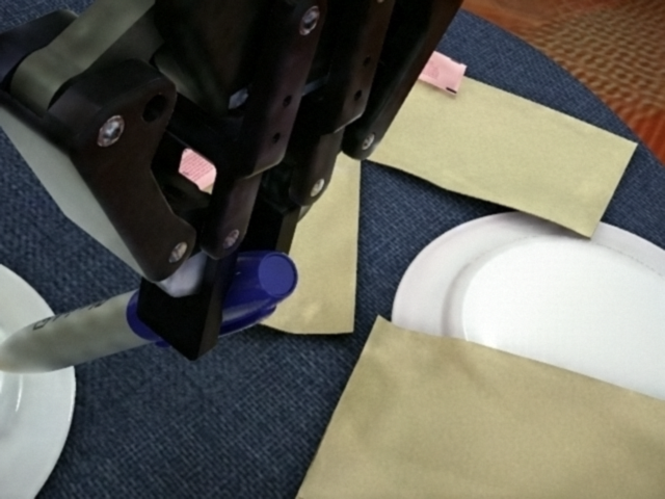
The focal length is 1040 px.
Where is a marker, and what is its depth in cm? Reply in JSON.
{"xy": [42, 342], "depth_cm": 31.1}
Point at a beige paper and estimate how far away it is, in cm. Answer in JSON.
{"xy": [505, 166], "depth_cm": 60.4}
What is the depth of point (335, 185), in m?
0.57
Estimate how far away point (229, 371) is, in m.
0.48
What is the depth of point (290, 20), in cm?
19.1
